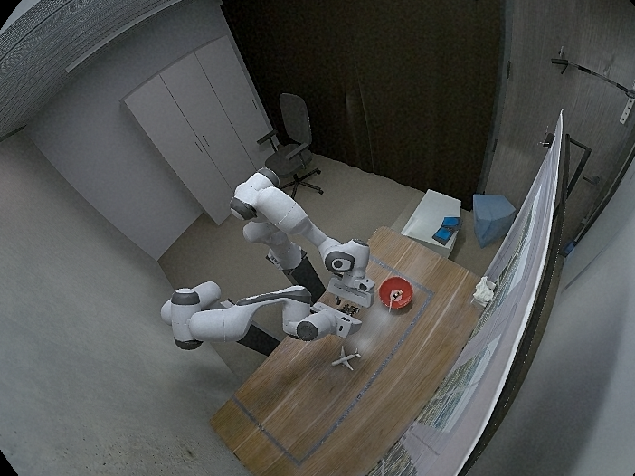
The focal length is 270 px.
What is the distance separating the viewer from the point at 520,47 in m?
1.00

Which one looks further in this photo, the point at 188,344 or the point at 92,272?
the point at 92,272

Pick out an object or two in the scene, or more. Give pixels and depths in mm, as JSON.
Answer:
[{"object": "blue bin", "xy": [491, 221], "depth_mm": 1864}, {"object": "red bowl", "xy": [393, 283], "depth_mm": 1264}]

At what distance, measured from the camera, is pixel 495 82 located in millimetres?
1270

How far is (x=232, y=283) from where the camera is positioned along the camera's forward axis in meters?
2.65

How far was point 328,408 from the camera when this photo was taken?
102.7 cm

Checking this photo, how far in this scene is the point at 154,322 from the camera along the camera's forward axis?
1643 millimetres

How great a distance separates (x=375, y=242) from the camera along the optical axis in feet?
4.80

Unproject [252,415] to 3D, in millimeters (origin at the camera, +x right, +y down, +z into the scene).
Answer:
(-322, 863, 1076)

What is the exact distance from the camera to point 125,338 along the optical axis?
1.13m

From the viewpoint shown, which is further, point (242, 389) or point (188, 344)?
point (242, 389)

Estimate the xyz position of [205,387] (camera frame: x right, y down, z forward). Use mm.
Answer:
(-735, 971, 1447)

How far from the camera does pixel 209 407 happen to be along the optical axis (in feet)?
4.10

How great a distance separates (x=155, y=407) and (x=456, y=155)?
8.660 ft

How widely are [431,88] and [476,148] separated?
0.60 metres

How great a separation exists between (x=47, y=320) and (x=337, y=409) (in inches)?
51.64

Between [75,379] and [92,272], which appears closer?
[75,379]

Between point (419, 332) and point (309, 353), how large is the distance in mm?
528
